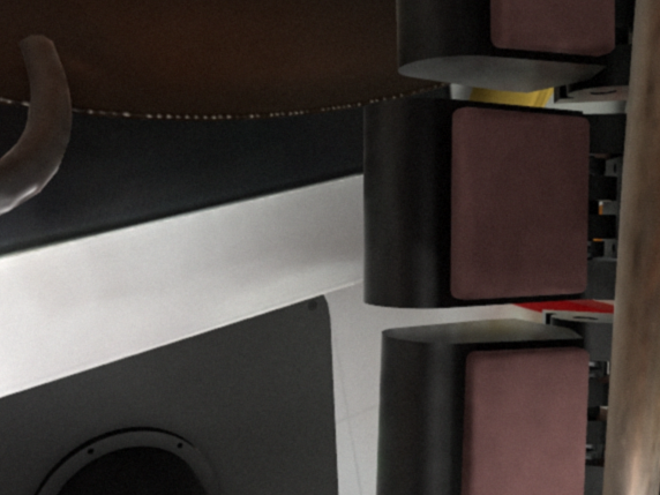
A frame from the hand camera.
How much more distant than the point at (57, 17) is the point at (195, 156) in inches? ~6.5 inches
Which one is closer to the lens, the point at (314, 310) or the point at (462, 488), in this image? the point at (462, 488)
Camera distance of the point at (574, 354) in inches? ~3.5 inches
